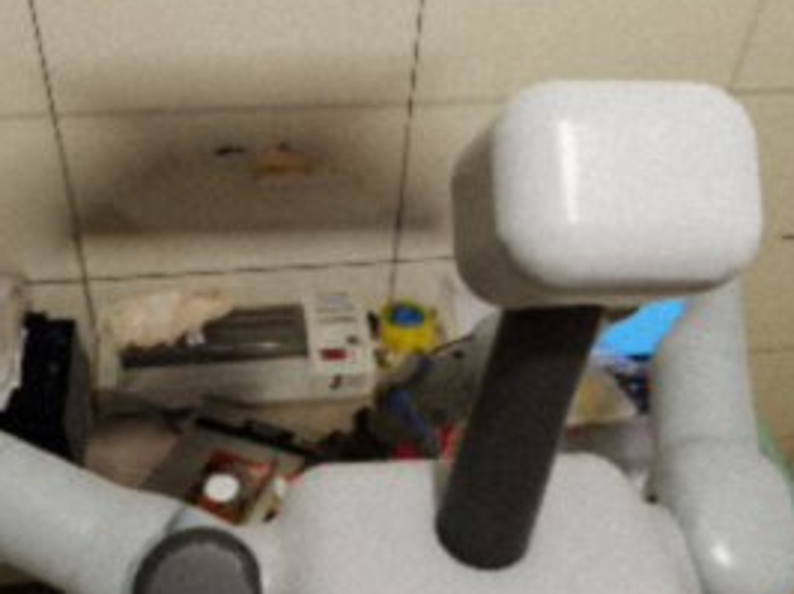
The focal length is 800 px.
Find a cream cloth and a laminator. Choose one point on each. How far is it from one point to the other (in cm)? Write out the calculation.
Cream cloth: pixel (183, 317), depth ~ 146.1 cm
Laminator: pixel (302, 347), depth ~ 149.7 cm
Difference across the image ~ 22.5 cm
Depth difference = 149.7 - 146.1 = 3.6 cm
Distance = sqrt(difference across the image**2 + depth difference**2) = sqrt(22.5**2 + 3.6**2) = 22.8 cm
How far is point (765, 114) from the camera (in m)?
1.53
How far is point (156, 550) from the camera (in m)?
0.59
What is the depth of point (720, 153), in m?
0.41
